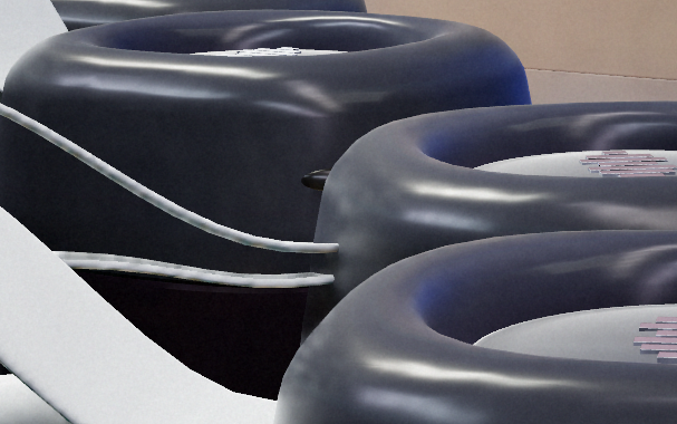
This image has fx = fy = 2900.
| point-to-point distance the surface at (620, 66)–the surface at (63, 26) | 1.161 m |
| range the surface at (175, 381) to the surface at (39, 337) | 0.025 m |
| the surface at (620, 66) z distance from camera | 1.817 m |
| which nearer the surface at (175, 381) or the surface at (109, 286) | the surface at (175, 381) |
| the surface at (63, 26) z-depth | 0.682 m |
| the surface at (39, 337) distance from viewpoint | 0.367 m |
